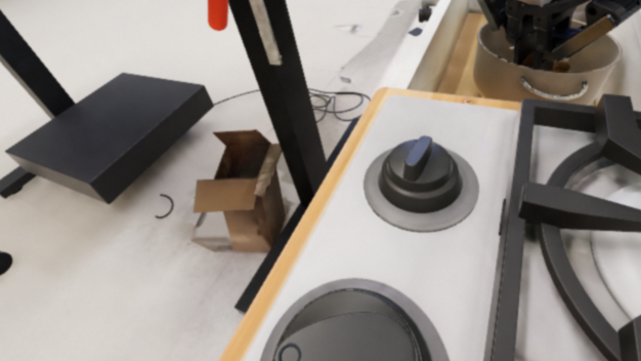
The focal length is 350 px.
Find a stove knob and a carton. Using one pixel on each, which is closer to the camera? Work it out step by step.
Stove knob: pixel (419, 174), depth: about 14.0 cm
Carton: pixel (246, 169), depth: about 85.1 cm
Compare the depths: 14.0 < 85.1
Closer to the camera: stove knob
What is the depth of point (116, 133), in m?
1.016
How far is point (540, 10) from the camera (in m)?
0.161
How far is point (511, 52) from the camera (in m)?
0.386
